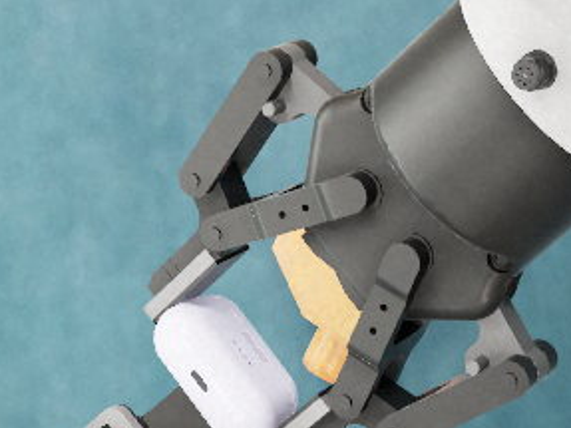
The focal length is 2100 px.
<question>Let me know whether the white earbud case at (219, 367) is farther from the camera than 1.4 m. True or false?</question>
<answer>false</answer>
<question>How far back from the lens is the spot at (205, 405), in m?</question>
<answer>about 0.693 m</answer>
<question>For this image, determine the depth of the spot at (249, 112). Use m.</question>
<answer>about 0.671 m</answer>
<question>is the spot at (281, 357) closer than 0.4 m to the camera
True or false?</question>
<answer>false</answer>
